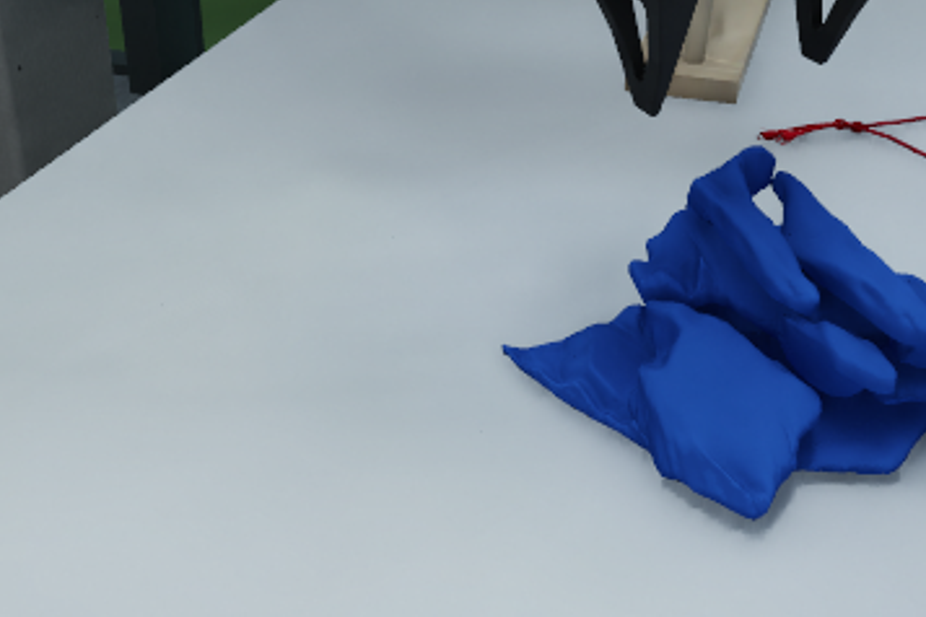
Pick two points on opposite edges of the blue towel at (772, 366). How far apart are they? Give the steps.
Physical size ≈ 13.5 cm
Opposite edges: (683, 484), (864, 246)
Apparent size = √((864 - 683)² + (484 - 246)²) = 299 px
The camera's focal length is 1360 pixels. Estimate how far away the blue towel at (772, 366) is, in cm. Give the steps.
Distance from the camera = focal length · physical size / apparent size = 1360 · 13.5 / 299 = 61.4 cm
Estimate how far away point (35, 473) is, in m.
0.60
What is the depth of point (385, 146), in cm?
89.4
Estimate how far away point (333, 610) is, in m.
0.53
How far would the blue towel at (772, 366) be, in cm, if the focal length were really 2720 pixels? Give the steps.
Distance from the camera = focal length · physical size / apparent size = 2720 · 13.5 / 299 = 122.8 cm
